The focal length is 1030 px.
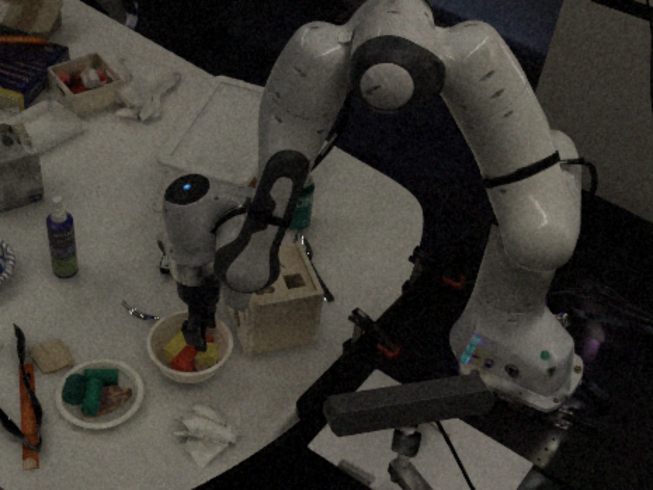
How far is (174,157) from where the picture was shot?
2103mm

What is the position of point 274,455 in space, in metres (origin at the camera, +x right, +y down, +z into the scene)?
(-0.134, 0.542, 2.649)

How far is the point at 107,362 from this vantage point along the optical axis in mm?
1848

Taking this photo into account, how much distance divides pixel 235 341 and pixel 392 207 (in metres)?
0.517

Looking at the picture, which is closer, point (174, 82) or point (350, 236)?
point (350, 236)

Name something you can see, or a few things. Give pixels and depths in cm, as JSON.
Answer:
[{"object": "crumpled paper napkin", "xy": [201, 441], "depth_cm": 175.5}, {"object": "dark blue box", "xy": [17, 69], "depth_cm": 240.3}, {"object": "tissue box", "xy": [10, 157], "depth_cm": 205.0}]

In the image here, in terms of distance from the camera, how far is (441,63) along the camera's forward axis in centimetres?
130.5

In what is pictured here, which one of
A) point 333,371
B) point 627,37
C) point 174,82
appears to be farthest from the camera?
point 627,37

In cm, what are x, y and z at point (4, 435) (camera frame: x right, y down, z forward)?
(-54.8, 32.5, 173.9)

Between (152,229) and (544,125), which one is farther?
(152,229)

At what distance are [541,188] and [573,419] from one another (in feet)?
1.461

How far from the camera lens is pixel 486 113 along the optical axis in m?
1.361

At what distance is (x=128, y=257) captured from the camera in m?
2.065

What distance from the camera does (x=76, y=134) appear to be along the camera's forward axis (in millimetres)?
2317

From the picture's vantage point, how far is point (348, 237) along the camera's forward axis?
85.28 inches

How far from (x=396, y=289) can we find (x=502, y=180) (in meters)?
0.685

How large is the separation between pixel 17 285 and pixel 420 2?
1.026 metres

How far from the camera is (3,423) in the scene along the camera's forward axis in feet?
5.668
